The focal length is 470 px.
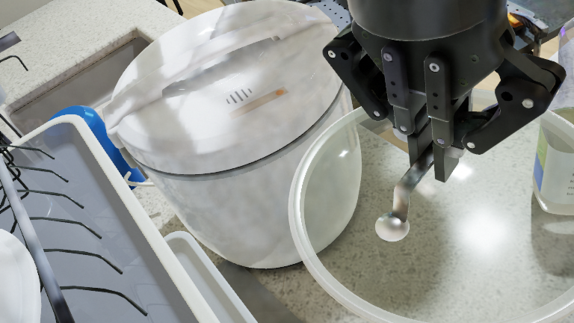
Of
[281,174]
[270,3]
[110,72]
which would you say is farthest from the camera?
[110,72]

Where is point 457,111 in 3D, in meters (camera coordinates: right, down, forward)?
(0.103, -0.030, 0.283)

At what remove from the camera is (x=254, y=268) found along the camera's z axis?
0.612m

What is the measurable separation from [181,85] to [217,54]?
5.4 cm

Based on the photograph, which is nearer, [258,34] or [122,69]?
[258,34]

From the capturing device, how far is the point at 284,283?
1.939 feet

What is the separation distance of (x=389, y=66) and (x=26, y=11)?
1.480 metres

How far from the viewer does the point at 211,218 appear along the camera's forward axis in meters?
0.507

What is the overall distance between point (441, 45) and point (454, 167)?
0.362 ft

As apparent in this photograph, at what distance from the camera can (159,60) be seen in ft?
1.771

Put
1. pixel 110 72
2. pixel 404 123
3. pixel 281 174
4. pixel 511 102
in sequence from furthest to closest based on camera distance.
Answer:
pixel 110 72, pixel 281 174, pixel 404 123, pixel 511 102

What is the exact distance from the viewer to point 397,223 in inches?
11.88

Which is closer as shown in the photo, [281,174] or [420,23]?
[420,23]

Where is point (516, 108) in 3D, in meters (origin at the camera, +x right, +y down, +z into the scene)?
(0.110, -0.026, 0.225)

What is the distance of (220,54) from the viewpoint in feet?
1.595

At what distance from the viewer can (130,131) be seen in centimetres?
46.7

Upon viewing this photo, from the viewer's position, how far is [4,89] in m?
1.132

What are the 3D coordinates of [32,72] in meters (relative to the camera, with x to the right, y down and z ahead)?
(-0.626, -0.220, 1.154)

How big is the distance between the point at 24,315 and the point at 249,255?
14.09 inches

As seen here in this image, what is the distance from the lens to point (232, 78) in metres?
0.487

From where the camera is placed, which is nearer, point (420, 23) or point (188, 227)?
point (420, 23)

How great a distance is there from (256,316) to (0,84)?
96.6 centimetres

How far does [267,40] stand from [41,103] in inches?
33.42
